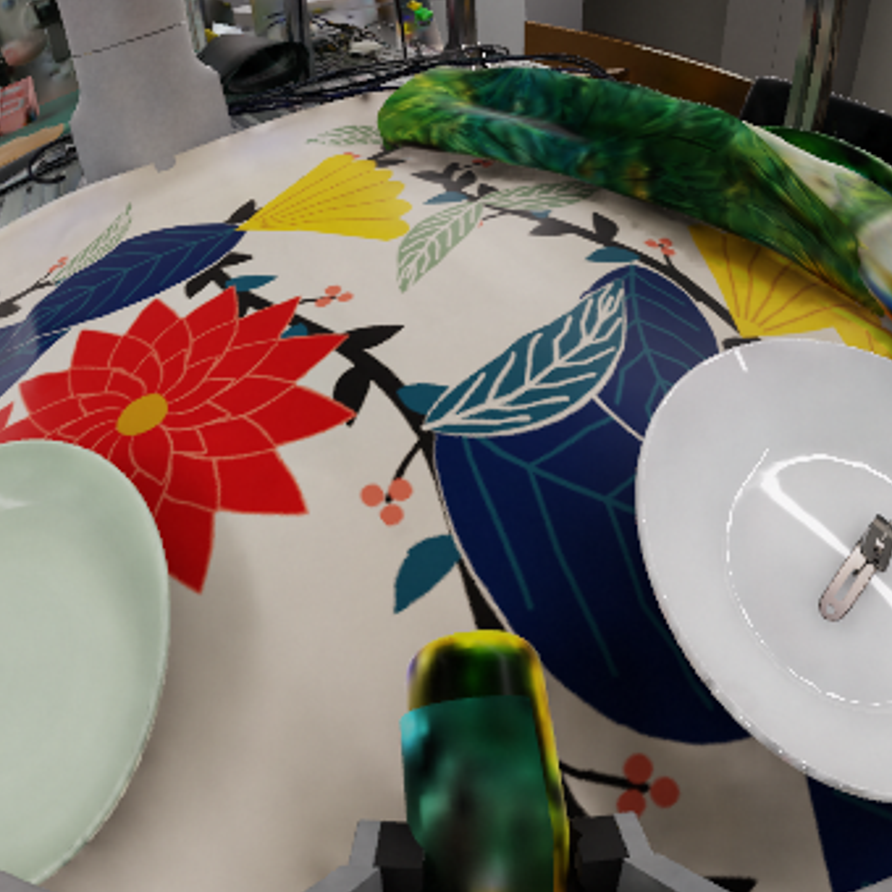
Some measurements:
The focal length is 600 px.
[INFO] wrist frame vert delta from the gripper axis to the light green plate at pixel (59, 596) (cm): 2.0 up
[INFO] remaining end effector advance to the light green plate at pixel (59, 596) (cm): 8.5
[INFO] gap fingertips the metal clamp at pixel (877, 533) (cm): 17.5
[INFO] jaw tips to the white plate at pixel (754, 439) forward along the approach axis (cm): 12.5
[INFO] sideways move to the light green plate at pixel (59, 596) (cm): 16.8 left
